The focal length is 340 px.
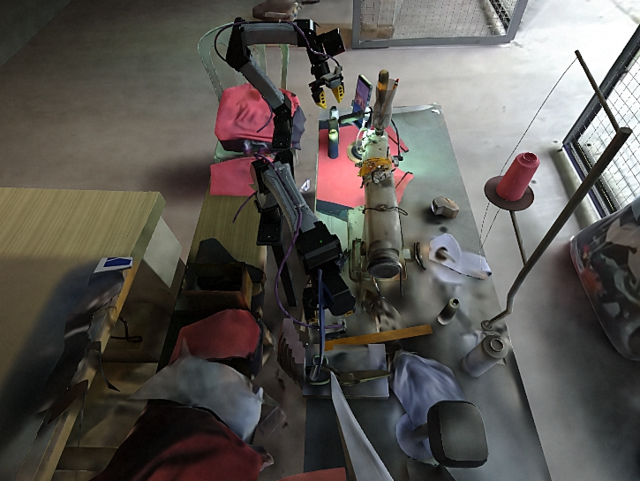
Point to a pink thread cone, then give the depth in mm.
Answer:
[514,176], 753 mm

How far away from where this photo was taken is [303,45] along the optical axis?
1.136m

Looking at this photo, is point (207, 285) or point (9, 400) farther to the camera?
point (207, 285)

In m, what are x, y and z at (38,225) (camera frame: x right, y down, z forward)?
(-0.943, -0.050, 1.148)

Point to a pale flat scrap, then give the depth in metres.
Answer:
[448,248], 1.073 metres

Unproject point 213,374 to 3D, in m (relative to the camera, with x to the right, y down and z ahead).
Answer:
(-0.356, 0.444, 1.145)

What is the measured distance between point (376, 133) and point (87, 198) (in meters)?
1.021

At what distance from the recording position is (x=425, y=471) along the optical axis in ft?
2.478

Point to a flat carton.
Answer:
[340, 360]

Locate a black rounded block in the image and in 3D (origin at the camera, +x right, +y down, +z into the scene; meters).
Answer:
[454, 434], at (0.232, 0.336, 0.599)

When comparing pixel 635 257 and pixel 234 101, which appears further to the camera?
pixel 234 101

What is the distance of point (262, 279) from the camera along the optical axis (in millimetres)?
1405

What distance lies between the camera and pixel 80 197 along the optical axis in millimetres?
1213

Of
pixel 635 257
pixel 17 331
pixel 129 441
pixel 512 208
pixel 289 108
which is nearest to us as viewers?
pixel 512 208

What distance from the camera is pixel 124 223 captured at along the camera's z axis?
1.141 meters

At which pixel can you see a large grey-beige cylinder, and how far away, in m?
(376, 232), 0.895 m

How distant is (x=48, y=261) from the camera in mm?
1068

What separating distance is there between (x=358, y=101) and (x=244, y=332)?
0.897m

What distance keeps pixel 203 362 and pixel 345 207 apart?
71.8 centimetres

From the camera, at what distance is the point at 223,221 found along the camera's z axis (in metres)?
1.643

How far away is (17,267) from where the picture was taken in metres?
1.059

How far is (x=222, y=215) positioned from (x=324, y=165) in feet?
2.024
